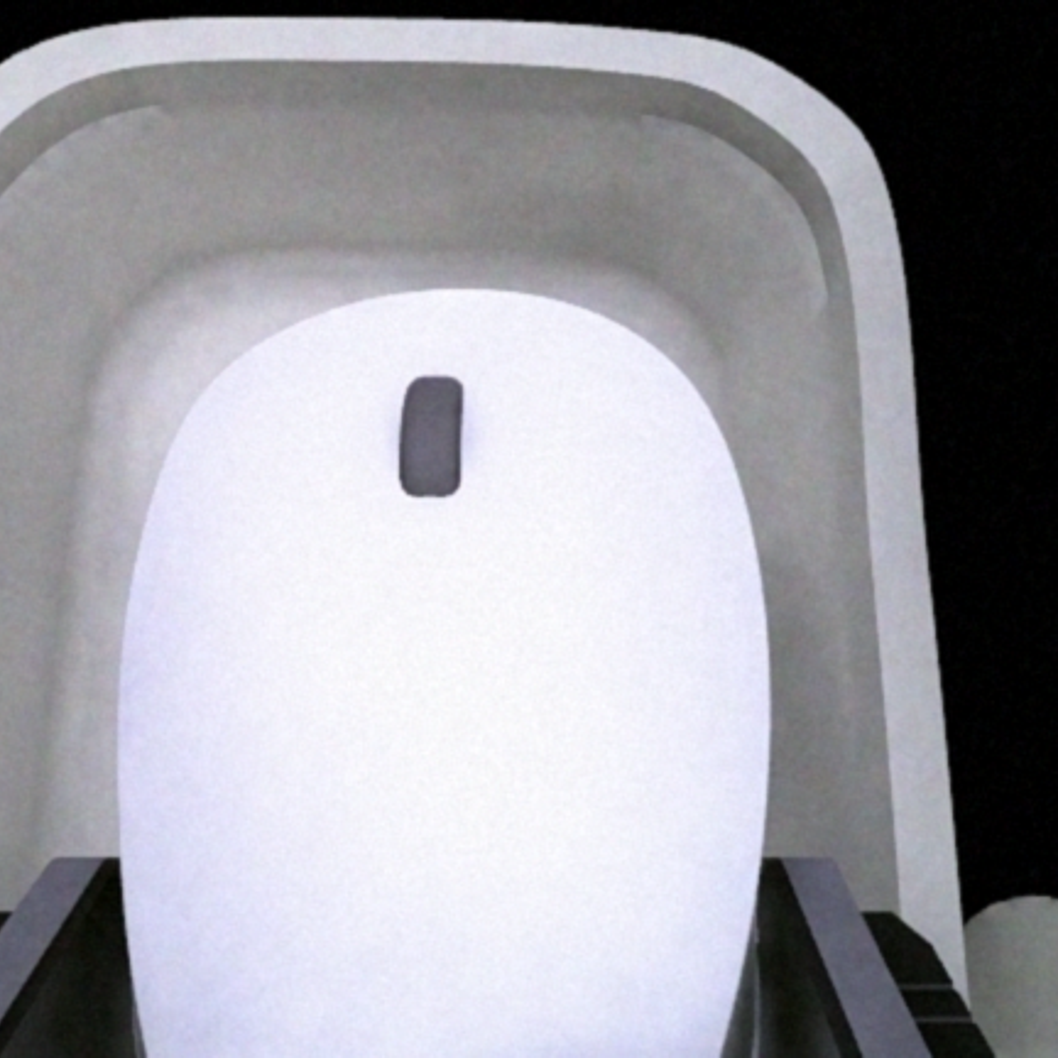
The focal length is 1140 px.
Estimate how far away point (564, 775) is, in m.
0.090
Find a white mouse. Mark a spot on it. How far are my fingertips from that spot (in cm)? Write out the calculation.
Where the fingertips would meet: at (445, 947), depth ≈ 11.3 cm
White mouse: at (437, 806), depth ≈ 8.8 cm
Ahead = object depth - fingertip depth = 8.8 - 11.3 = -2.5 cm
Right of the fingertips ≈ 0.1 cm
Down from the fingertips ≈ -2.0 cm
Straight-line distance = sqrt(ahead^2 + right^2 + down^2) = sqrt((-2.5)^2 + 0.1^2 + (-2.0)^2) = 3.2 cm
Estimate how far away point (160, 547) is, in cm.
10.9
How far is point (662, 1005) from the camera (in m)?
0.089
